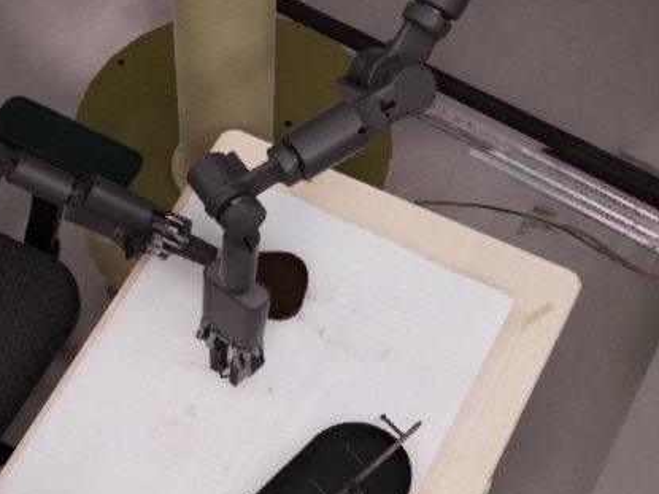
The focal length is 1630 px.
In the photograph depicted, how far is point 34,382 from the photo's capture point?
99.83 inches

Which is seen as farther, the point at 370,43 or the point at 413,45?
the point at 370,43

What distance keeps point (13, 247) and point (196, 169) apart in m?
0.697

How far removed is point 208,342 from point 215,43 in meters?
0.472

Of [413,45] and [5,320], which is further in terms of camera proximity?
[5,320]

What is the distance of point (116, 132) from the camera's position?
286.1 centimetres

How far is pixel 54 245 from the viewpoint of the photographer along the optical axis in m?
2.693

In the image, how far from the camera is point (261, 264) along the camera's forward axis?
2.386 m

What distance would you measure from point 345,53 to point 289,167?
0.994 metres

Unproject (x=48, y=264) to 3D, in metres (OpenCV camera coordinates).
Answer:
(-0.451, 0.028, 2.607)

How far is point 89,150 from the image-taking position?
2414 millimetres

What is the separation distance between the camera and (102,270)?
9.416 feet

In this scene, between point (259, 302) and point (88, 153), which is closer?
point (259, 302)

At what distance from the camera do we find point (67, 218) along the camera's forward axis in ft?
7.430

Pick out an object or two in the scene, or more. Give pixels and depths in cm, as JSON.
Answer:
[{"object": "black stand", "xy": [364, 483], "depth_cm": 220.5}]

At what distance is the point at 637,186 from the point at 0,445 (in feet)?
4.321

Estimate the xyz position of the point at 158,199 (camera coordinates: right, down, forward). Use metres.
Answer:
(-0.294, -0.082, 2.789)

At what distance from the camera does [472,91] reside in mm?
3305
